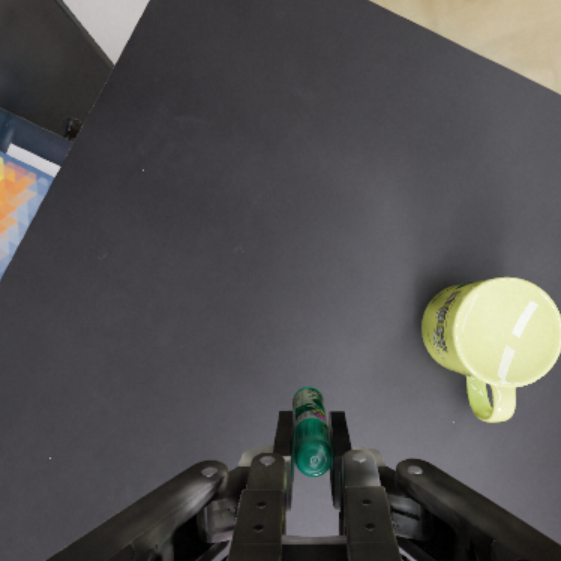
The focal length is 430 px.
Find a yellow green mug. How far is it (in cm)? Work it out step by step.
Location: (470, 320)
Opposite edges: (460, 285), (532, 382)
Apparent size = √((532 − 460)² + (382 − 285)²) = 121 px
Real size ≈ 9.2 cm
Distance from the camera = focal length × real size ÷ apparent size = 430 × 9.2 ÷ 121 = 32.7 cm
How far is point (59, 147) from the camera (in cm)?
70.6
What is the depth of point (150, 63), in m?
0.43
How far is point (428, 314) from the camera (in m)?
0.41
